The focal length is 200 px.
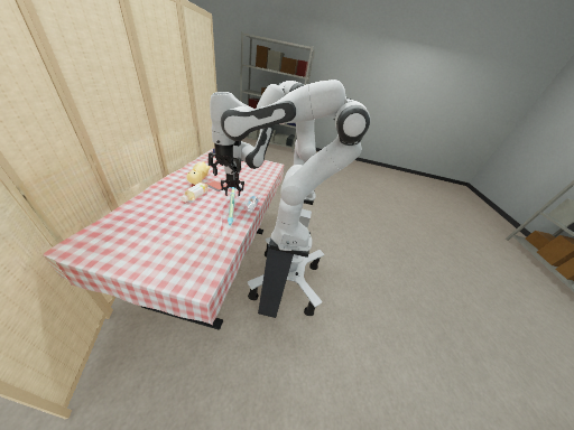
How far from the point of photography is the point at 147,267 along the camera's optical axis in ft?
2.706

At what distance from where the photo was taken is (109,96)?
109.0 cm

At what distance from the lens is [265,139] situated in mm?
1010

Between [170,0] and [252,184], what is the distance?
1183 millimetres

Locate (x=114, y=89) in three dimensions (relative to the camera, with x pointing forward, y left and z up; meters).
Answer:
(1.106, 0.966, 0.708)

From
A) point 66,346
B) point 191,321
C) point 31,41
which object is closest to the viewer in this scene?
point 31,41

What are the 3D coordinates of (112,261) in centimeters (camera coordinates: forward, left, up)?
(81.9, 72.4, -19.3)

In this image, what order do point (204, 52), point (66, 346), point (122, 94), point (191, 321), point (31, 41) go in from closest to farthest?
point (31, 41)
point (66, 346)
point (122, 94)
point (191, 321)
point (204, 52)

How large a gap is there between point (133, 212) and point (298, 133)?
1.017 m

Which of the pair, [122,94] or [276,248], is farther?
[122,94]

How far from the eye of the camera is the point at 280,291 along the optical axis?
4.129 ft

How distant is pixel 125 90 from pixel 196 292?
4.140ft

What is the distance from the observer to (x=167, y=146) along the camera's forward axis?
1562 mm

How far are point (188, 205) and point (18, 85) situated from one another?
74.0 cm

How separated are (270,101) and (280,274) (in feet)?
3.066

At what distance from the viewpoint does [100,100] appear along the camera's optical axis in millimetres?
1053

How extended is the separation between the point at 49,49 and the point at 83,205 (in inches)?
27.00

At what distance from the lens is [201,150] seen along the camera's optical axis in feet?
6.062

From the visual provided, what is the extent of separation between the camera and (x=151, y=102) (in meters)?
1.336

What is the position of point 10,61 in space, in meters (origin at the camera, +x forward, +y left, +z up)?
(0.702, 0.985, 0.550)

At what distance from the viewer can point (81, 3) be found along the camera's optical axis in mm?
881

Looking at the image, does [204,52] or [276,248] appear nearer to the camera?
[276,248]

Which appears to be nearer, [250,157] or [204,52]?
[250,157]
